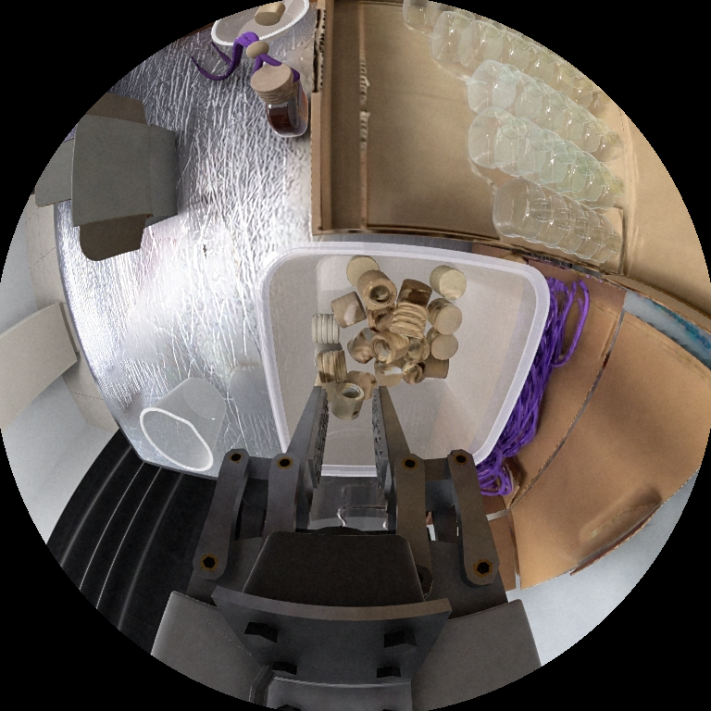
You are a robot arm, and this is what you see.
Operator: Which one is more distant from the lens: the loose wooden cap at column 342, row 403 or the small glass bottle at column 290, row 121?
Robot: In terms of distance to the camera, between the loose wooden cap at column 342, row 403 and the small glass bottle at column 290, row 121 the larger belongs to the loose wooden cap.
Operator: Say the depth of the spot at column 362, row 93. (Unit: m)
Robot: The spot at column 362, row 93 is at a depth of 0.093 metres.
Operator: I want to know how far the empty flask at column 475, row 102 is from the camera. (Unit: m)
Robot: The camera is separated from the empty flask at column 475, row 102 by 0.082 metres.
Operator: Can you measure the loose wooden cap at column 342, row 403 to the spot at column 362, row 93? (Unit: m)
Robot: A straight line from the loose wooden cap at column 342, row 403 to the spot at column 362, row 93 would be 0.198 metres long.
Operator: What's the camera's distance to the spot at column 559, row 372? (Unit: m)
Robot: From where the picture was taken, the spot at column 559, row 372 is about 0.175 metres away.
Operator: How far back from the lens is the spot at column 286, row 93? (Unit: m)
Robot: From the lens, the spot at column 286, row 93 is about 0.065 metres away.
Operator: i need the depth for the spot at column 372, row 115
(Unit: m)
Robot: The spot at column 372, row 115 appears at a camera distance of 0.101 metres.
